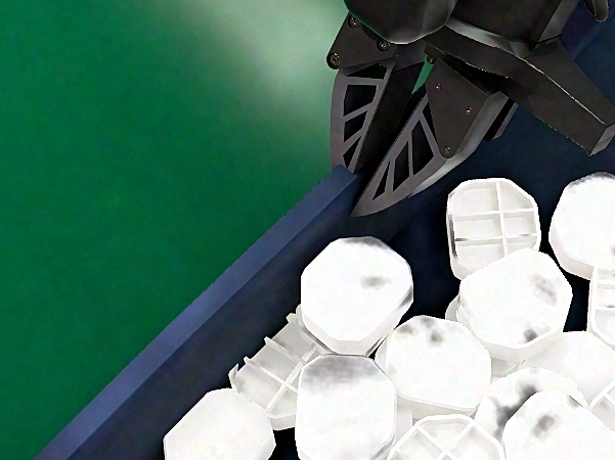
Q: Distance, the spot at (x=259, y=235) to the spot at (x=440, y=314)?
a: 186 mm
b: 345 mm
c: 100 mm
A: c
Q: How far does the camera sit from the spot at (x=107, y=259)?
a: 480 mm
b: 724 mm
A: b
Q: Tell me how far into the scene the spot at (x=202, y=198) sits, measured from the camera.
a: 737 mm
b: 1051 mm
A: a
